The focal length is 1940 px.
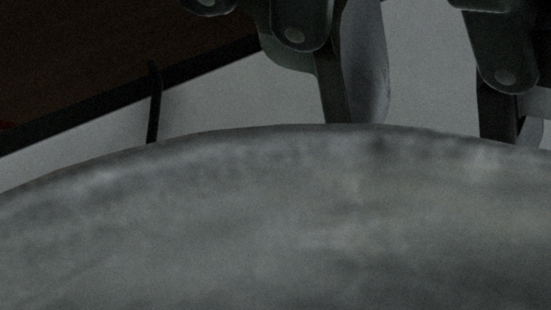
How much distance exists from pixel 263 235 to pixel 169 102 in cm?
37.7

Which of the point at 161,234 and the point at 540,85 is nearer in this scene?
the point at 161,234

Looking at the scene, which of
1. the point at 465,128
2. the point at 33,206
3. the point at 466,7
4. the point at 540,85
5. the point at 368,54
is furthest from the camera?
the point at 465,128

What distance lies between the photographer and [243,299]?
1.042 ft

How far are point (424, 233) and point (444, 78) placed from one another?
0.370 m

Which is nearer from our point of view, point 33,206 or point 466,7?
point 33,206

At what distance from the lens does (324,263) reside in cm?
31.5

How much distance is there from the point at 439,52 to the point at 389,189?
38.3cm

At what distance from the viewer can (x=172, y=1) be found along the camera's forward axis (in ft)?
5.789

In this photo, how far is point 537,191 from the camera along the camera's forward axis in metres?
0.300

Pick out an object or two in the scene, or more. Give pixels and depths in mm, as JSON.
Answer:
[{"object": "black keyboard cable", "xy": [156, 107], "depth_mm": 672}]

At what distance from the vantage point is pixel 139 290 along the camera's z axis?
0.312 metres

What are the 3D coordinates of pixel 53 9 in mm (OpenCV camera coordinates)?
(-204, -133, 1777)

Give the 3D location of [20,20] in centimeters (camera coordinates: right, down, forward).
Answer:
(-23.3, -12.2, 177.3)

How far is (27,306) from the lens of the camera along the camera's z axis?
0.307 m

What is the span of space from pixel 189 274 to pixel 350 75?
9.2cm

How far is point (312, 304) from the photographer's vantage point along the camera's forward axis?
32.0 centimetres

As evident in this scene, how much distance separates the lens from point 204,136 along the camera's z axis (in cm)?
30.7
